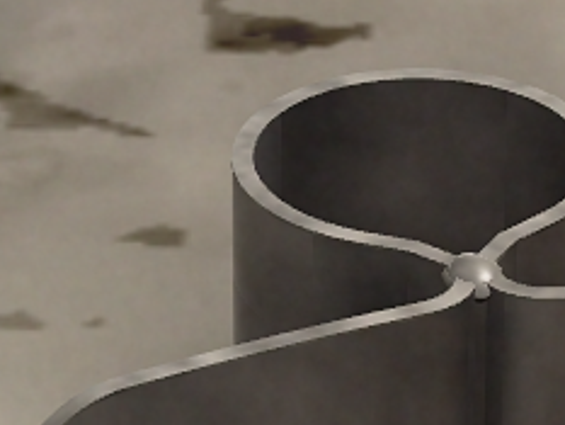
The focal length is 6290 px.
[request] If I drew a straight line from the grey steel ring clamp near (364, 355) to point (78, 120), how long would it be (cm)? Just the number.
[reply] 9.7
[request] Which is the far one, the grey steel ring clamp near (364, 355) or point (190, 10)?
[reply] point (190, 10)
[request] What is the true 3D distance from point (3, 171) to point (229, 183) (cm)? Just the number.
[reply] 2.4
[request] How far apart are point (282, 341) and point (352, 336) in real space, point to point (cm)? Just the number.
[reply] 0.7
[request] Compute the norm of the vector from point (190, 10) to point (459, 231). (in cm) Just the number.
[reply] 7.2
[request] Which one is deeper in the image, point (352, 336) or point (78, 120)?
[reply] point (78, 120)
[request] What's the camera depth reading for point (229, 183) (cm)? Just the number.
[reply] 66.3
